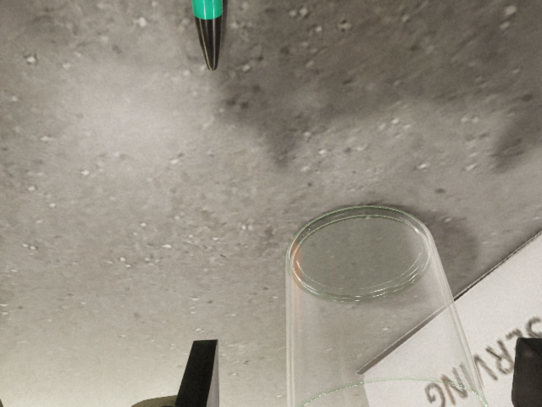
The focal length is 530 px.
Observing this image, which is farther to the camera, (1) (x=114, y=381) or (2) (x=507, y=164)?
(1) (x=114, y=381)

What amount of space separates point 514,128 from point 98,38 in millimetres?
169

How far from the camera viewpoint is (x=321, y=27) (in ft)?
0.612

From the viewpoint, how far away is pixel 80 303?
1.013 feet

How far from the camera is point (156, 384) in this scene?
386 mm

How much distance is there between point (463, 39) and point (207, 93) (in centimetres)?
9.7

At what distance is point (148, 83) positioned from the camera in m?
0.202

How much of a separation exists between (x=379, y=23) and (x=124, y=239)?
0.532 feet

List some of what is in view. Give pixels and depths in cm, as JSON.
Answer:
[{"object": "green pen", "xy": [210, 48], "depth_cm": 18.3}]

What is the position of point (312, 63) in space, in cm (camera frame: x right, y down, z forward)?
(1.5, -5.2, 19.7)

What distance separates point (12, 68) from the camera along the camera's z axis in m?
0.197

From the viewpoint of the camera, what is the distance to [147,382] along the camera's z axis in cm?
38.4

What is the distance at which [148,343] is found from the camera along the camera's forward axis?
34.4 cm

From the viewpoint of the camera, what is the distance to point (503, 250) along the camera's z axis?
27.9 cm

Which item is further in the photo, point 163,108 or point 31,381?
point 31,381

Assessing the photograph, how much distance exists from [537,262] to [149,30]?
0.213m

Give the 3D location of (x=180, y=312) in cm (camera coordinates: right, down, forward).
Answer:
(-5.4, 6.6, 31.7)

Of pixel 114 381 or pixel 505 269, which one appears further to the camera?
pixel 114 381
